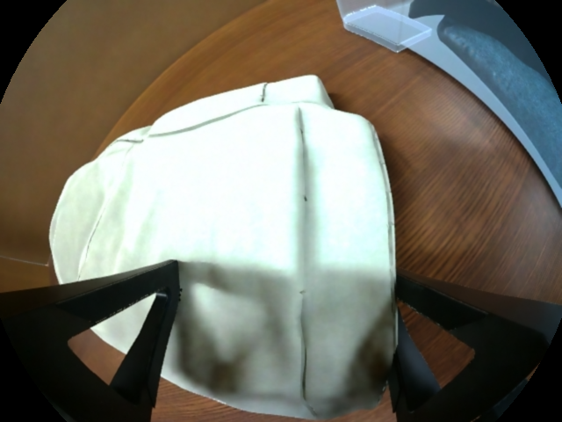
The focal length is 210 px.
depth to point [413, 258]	8.8 cm
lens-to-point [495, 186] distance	7.7 cm
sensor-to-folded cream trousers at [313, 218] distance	7.2 cm
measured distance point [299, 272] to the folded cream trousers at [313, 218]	2.0 cm
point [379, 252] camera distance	6.2 cm
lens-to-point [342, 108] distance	12.0 cm
